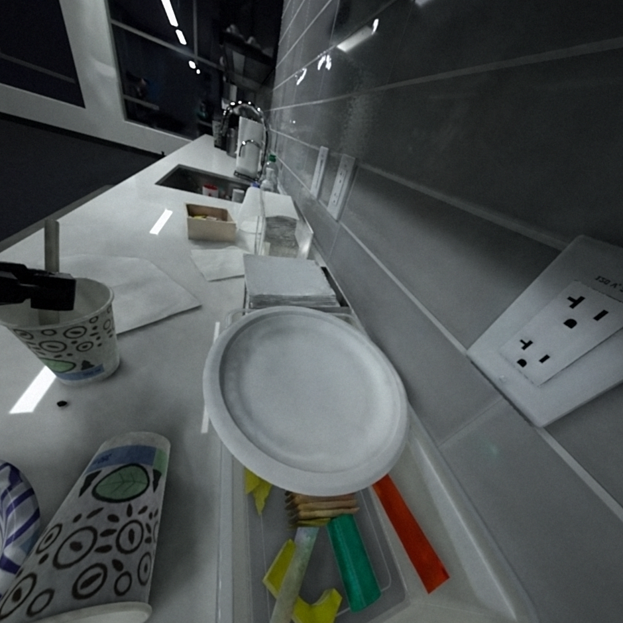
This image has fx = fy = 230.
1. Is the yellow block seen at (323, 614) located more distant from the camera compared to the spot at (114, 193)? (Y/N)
N
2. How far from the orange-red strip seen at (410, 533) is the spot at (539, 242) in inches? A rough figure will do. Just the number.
11
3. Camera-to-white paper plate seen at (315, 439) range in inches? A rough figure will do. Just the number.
8
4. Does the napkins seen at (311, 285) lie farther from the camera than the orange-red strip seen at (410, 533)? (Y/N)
Y
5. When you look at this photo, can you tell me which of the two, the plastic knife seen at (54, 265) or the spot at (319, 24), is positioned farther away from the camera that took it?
spot at (319, 24)
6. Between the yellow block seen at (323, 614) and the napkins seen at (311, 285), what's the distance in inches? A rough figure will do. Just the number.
14
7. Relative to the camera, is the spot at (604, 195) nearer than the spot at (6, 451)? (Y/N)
Y
